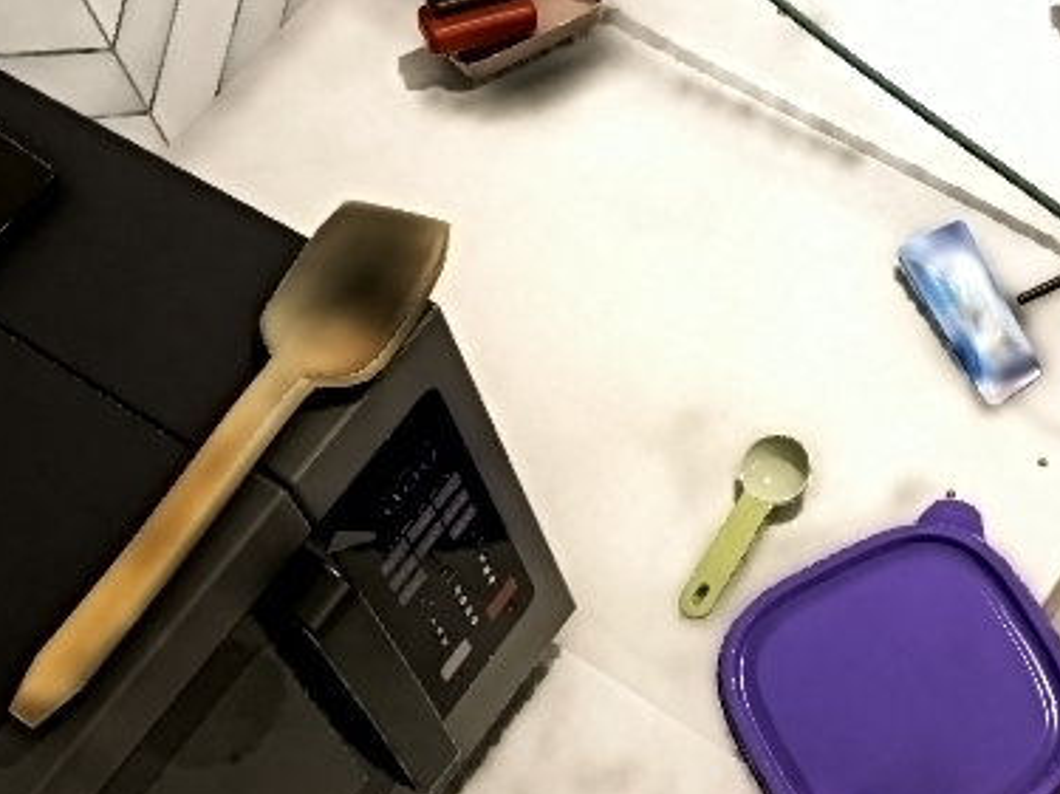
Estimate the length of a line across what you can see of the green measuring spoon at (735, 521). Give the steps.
Actual size ~ 10.8 cm
Edge pixels: (681, 592), (798, 441)
Size in the image = sqrt((798 - 681)**2 + (592 - 441)**2) = 191 px
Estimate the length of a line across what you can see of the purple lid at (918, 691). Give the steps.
Actual size ~ 17.5 cm
Edge pixels: (752, 775), (1051, 625)
Size in the image = sqrt((1051 - 752)**2 + (775 - 625)**2) = 335 px
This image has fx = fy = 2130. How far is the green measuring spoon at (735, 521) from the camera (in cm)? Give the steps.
Depth = focal length * actual size / size in the image = 2130 * 10.8 / 191 = 120.4 cm
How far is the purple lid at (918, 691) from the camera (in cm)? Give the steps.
Depth = focal length * actual size / size in the image = 2130 * 17.5 / 335 = 111.3 cm
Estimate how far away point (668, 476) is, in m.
1.22
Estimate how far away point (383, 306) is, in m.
0.91
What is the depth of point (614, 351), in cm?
128.1
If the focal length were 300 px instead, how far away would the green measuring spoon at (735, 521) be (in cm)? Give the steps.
Depth = focal length * actual size / size in the image = 300 * 10.8 / 191 = 17.0 cm
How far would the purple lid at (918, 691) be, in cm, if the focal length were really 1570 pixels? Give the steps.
Depth = focal length * actual size / size in the image = 1570 * 17.5 / 335 = 82.0 cm
